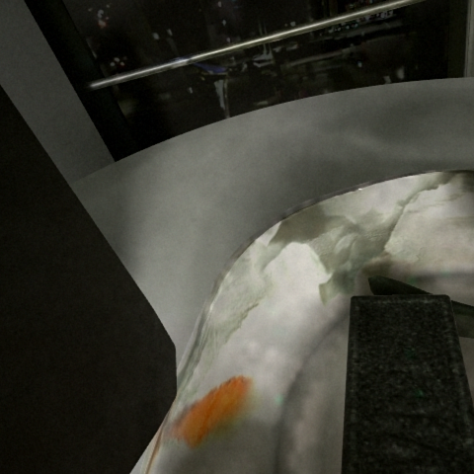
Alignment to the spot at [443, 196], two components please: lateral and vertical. right: 7.8 cm, up: 4.0 cm
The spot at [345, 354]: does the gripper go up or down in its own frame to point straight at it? down
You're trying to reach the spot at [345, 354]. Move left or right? right
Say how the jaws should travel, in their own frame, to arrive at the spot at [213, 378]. left: 4.4 cm, down: 4.2 cm, forward: 8.5 cm
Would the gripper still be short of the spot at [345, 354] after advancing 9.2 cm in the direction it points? yep
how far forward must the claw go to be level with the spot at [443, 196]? 14.2 cm
